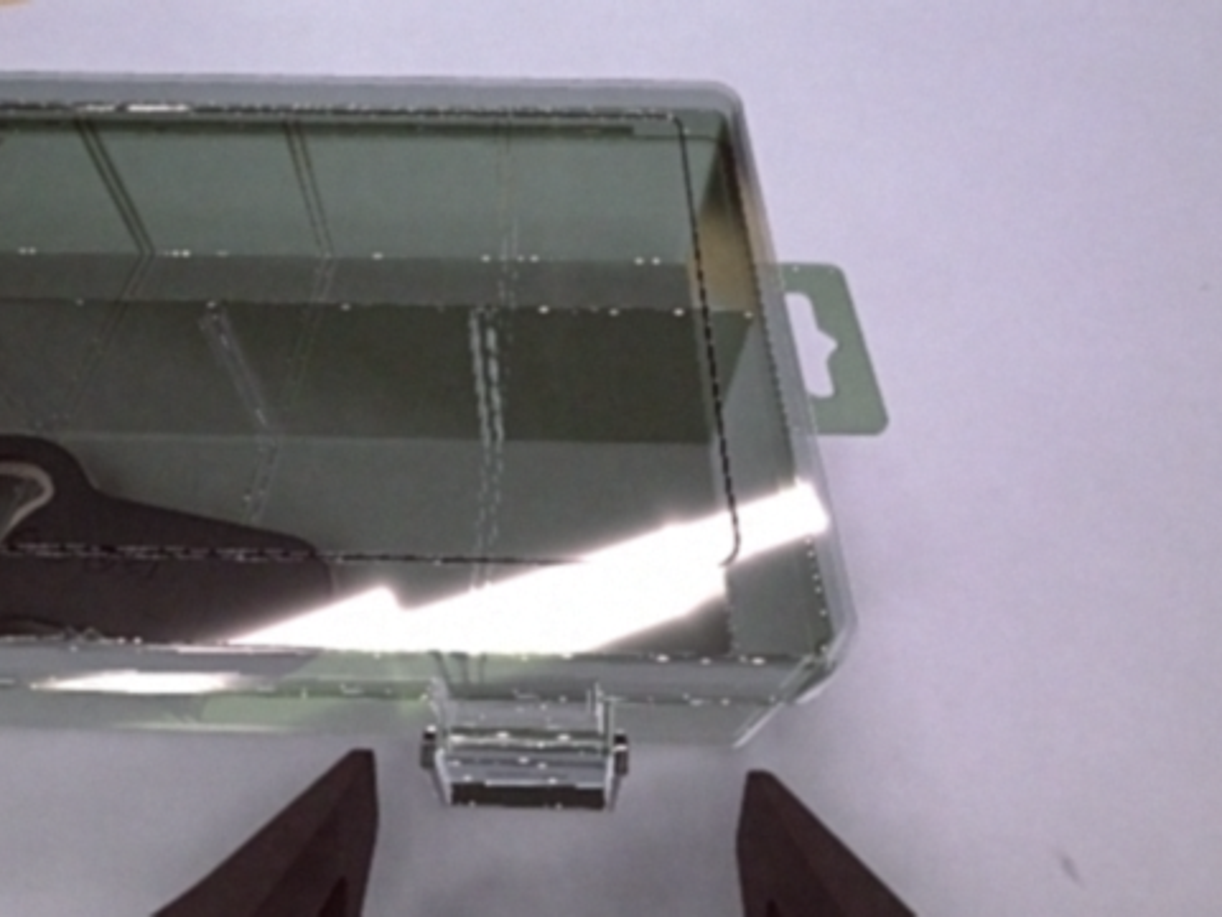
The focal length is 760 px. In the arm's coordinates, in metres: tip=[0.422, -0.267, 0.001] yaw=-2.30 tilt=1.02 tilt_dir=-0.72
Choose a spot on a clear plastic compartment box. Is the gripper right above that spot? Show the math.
Clear plastic compartment box: at (367, 518)
Spot straight below the gripper: (557, 827)
Offset right in the image ≈ -0.026 m
Offset up in the image ≈ 0.028 m
Image right, in the arm's axes = (cos(yaw), sin(yaw)) = (cos(-2.30), sin(-2.30)) = (-0.666, -0.746)
Image up, in the arm's axes = (-sin(yaw), cos(yaw)) = (0.746, -0.666)
Move = offset right * image right + offset up * image up = -0.026 * (-0.666, -0.746) + 0.028 * (0.746, -0.666) = (0.038, 0.001) m
New position = tip + move = (0.422, -0.267) + (0.038, 0.001) = (0.460, -0.266) m
Length of the move = sqrt(0.038^2 + 0.001^2) = 0.038 m
Lined up (within 0.02 m)? 0.038 >= 0.02, so no
